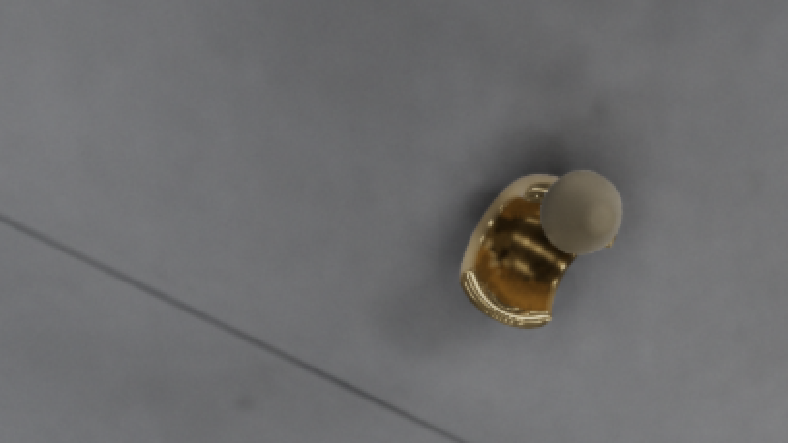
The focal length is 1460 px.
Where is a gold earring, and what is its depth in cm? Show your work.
Location: (517, 233)
Edges: (481, 311), (593, 172)
Size in pixels = sqrt((593 - 481)**2 + (311 - 172)**2) = 179 px
Physical size ~ 1.5 cm
Distance from the camera = focal length * physical size / size in pixels = 1460 * 1.5 / 179 = 12.2 cm
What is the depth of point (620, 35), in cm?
11.7
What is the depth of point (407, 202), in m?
0.127
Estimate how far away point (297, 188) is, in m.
0.127
